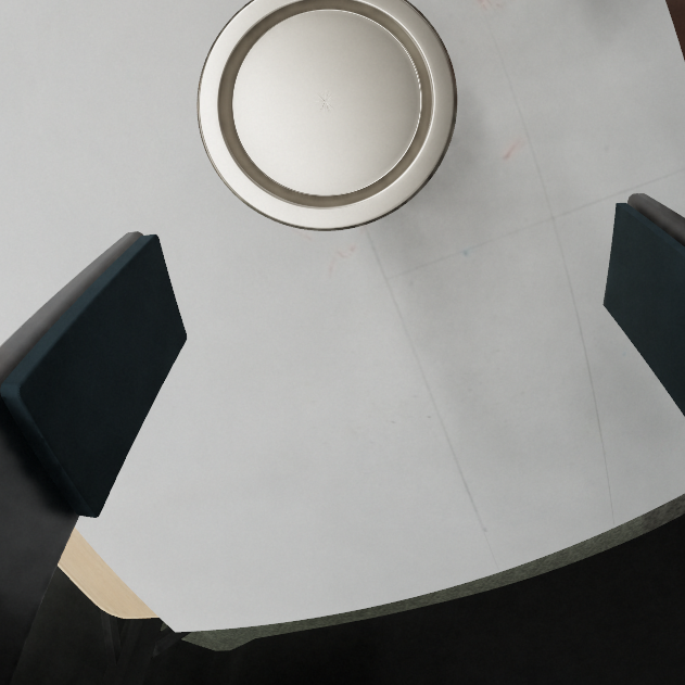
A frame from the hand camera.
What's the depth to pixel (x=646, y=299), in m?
around 0.064 meters
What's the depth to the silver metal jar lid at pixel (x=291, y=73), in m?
around 0.115 meters
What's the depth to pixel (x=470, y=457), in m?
around 0.291 meters
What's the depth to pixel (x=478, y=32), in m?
around 0.191 meters
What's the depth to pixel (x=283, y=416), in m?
around 0.283 meters
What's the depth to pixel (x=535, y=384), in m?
around 0.268 meters
